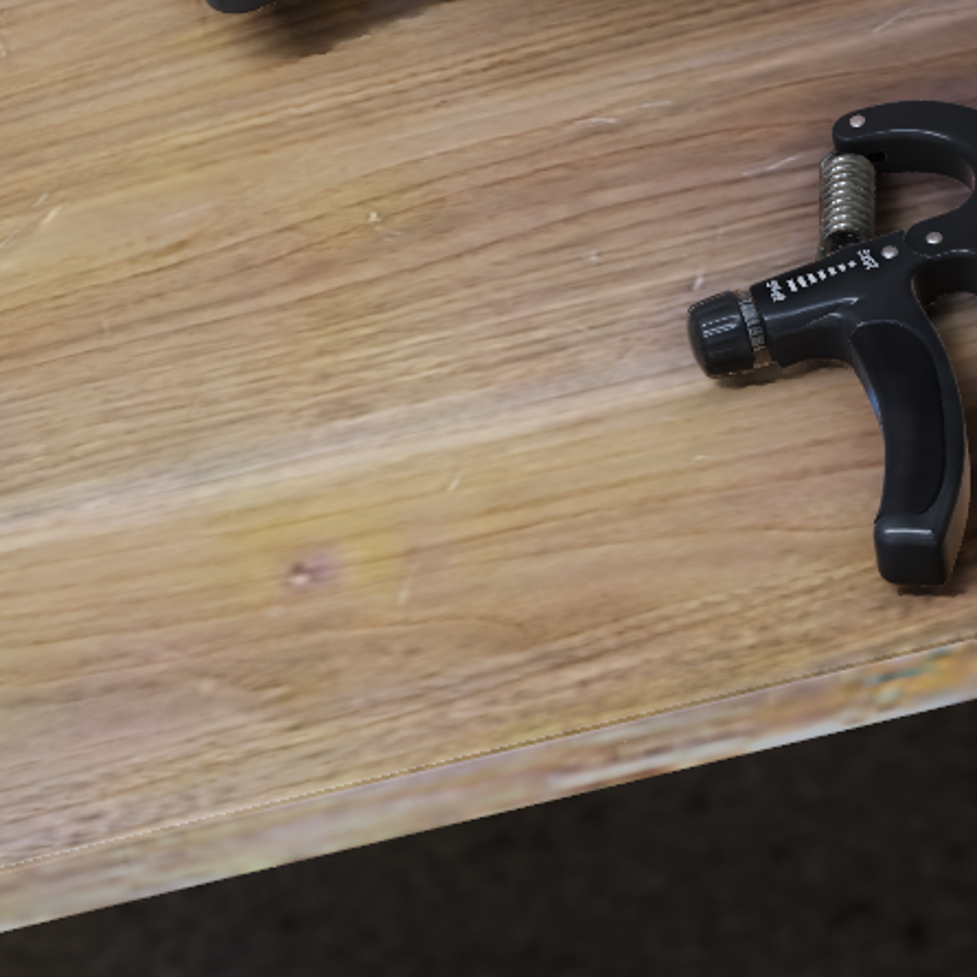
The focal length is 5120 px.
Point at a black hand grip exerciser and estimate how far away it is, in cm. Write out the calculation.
Pixel: (879, 325)
Endpoints: (688, 335), (941, 343)
Size in pixels = √((941 - 688)² + (343 - 335)²) = 253 px
Real size ≈ 6.5 cm
Distance = focal length × real size / size in pixels = 5120 × 6.5 / 253 = 131.5 cm
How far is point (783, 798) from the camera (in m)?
2.297
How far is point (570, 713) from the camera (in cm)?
123.9
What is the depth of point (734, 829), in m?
2.290
